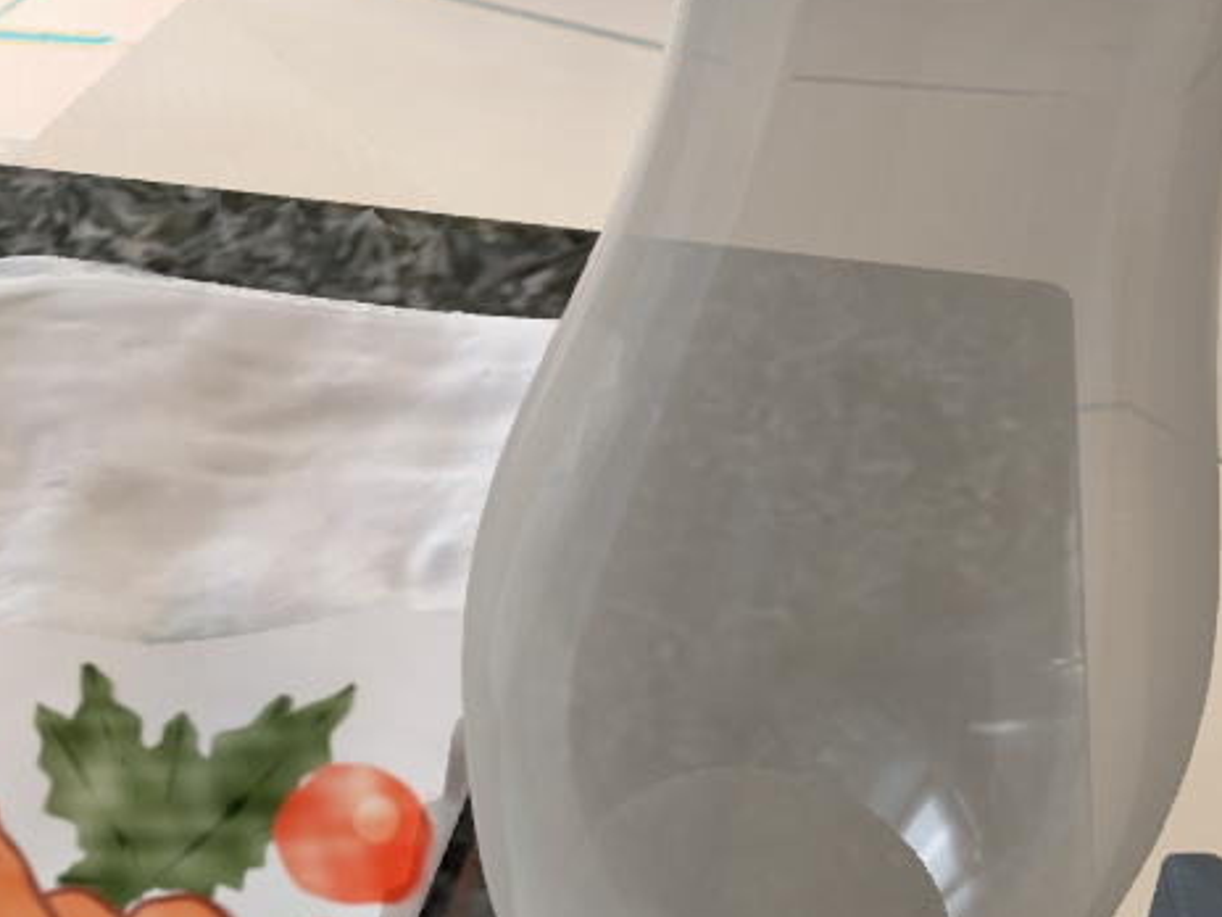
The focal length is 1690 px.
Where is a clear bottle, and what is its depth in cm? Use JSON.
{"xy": [857, 386], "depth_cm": 15.5}
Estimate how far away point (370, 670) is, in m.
0.314
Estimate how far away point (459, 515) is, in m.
0.334
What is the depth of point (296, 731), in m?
0.307
